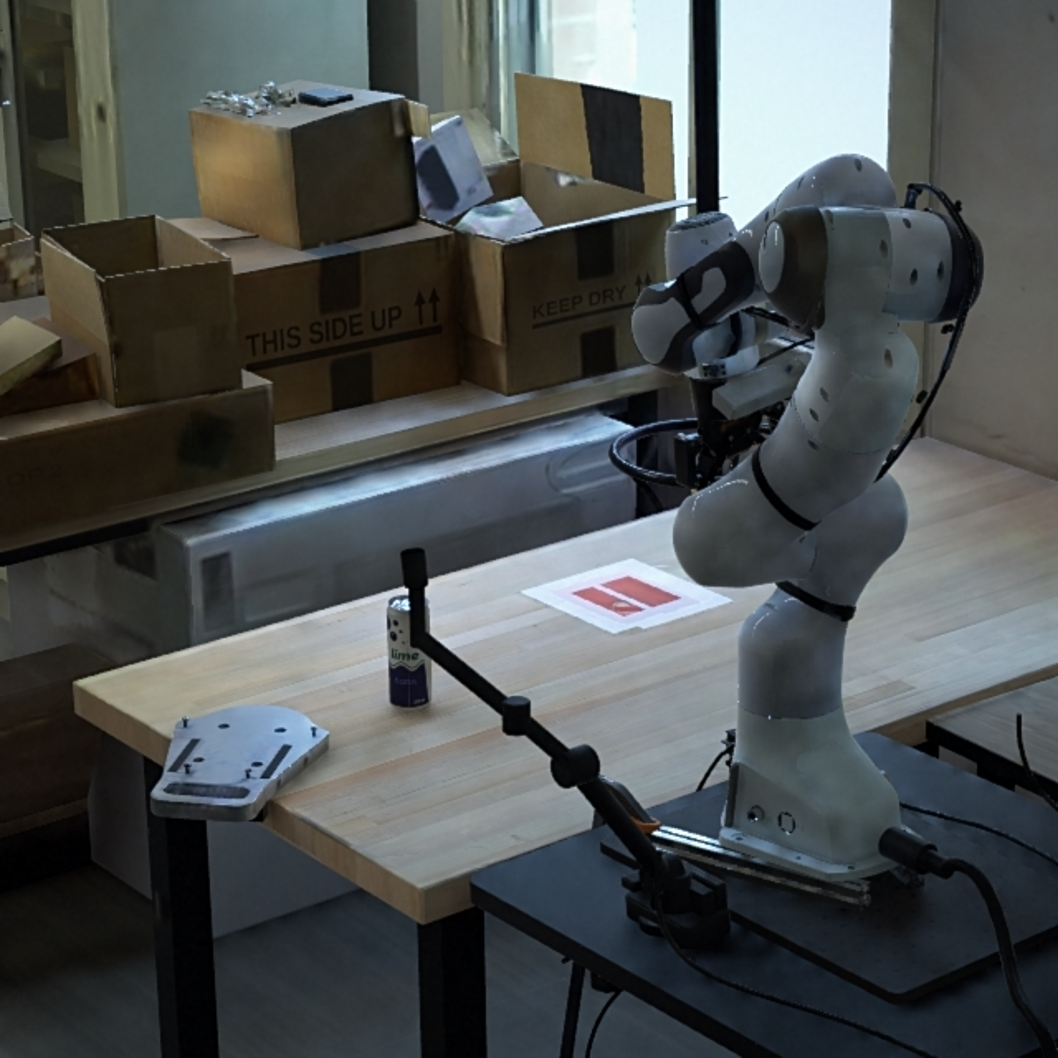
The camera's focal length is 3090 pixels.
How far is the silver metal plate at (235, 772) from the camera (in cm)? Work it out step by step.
Real size ~ 16.6 cm
Edges: (165, 760), (308, 765)
Size in the image = sqrt((308 - 165)**2 + (765 - 760)**2) = 143 px
Depth = focal length * real size / size in the image = 3090 * 16.6 / 143 = 358.7 cm
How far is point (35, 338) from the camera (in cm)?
449.5
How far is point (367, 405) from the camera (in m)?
4.945
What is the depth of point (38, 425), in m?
4.424
